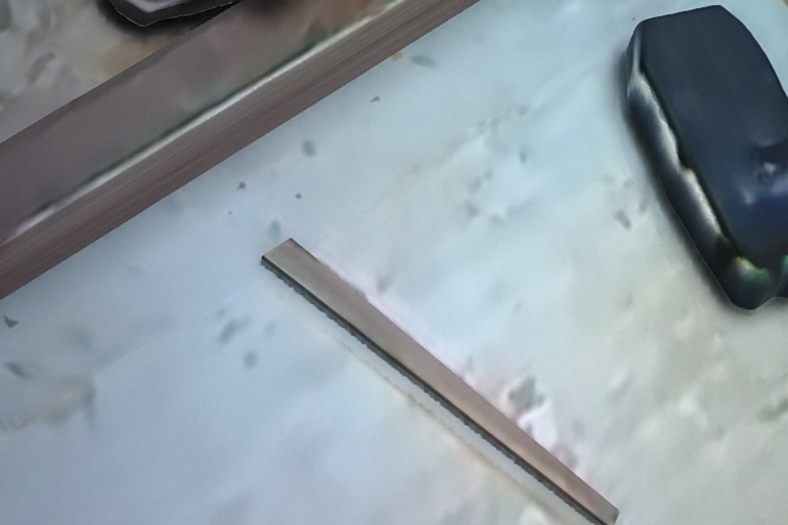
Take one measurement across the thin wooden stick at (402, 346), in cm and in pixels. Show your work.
True size ≈ 15.7 cm
Endpoints: (275, 247), (618, 515)
Size in pixels = √((618 - 275)² + (515 - 247)²) = 435 px
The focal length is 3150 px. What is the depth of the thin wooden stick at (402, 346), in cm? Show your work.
Distance = focal length × true size / size in pixels = 3150 × 15.7 / 435 = 113.7 cm
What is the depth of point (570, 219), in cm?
117.9
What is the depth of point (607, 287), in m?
1.169
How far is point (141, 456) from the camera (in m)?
1.092
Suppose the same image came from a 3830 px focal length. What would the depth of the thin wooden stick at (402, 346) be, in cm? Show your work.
Distance = focal length × true size / size in pixels = 3830 × 15.7 / 435 = 138.2 cm
